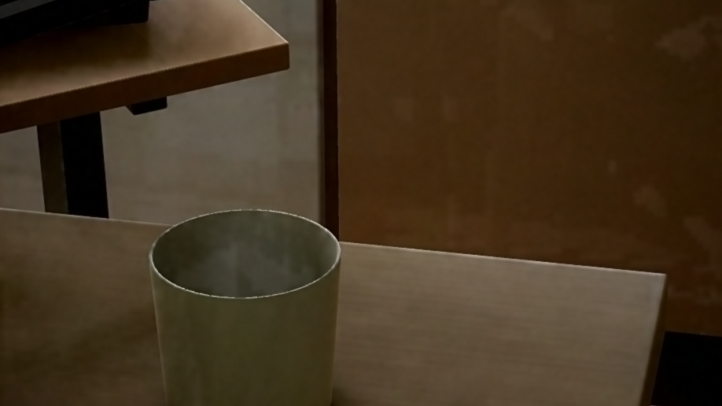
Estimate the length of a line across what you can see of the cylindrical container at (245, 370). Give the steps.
Actual span ≈ 11.5 cm
Edge pixels: (156, 326), (336, 326)
Span in pixels = 336 − 156 = 180 px
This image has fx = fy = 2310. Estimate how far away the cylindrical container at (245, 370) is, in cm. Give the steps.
Depth = focal length × actual span / span in pixels = 2310 × 11.5 / 180 = 147.6 cm
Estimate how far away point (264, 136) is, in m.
3.151
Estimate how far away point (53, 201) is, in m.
2.468
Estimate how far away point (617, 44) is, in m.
2.987
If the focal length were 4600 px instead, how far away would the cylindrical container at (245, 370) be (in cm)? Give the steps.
Depth = focal length × actual span / span in pixels = 4600 × 11.5 / 180 = 293.9 cm
